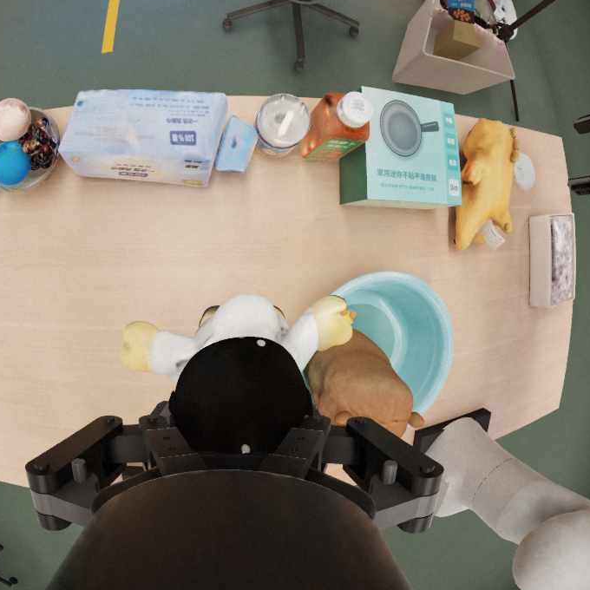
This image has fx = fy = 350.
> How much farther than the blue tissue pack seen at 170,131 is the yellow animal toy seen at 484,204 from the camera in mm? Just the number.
123
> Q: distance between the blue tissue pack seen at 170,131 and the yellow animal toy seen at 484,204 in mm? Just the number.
448
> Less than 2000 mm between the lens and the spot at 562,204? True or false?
True.
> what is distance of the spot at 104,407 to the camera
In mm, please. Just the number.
467
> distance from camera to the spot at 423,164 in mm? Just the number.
428
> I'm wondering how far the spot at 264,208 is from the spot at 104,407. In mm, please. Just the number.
383
